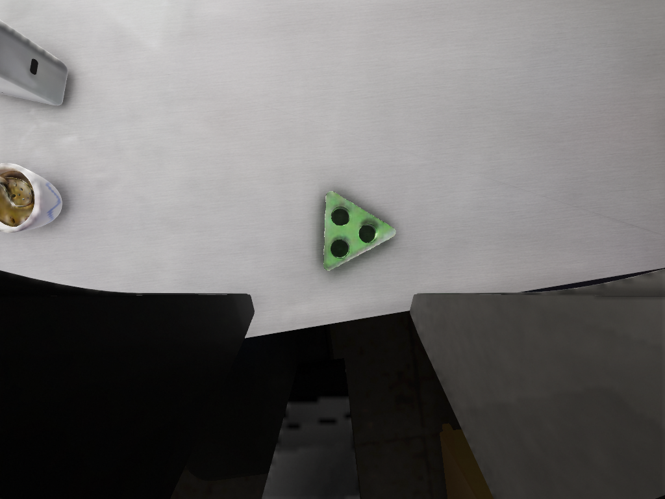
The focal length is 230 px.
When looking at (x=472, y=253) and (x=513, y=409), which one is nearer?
(x=513, y=409)

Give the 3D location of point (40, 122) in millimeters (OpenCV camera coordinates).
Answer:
(-203, -88, 157)

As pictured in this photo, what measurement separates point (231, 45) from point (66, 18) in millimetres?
114

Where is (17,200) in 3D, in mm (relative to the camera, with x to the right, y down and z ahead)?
(-199, -31, 142)

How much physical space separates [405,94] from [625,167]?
6.50 inches

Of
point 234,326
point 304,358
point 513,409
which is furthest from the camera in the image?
point 304,358

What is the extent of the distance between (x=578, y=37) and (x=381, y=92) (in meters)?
0.142

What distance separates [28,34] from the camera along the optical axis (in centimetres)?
15.5

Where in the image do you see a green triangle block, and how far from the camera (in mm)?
[355, 243], 152 mm

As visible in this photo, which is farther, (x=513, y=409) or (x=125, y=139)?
(x=125, y=139)

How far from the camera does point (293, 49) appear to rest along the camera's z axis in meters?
0.156

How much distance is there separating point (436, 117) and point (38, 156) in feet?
0.917

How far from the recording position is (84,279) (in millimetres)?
160

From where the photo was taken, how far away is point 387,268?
0.161 metres

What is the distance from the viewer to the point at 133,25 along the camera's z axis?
0.155 meters

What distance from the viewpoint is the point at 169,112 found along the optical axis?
0.516 feet

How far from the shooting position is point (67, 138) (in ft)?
0.516

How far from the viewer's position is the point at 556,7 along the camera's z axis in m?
0.156
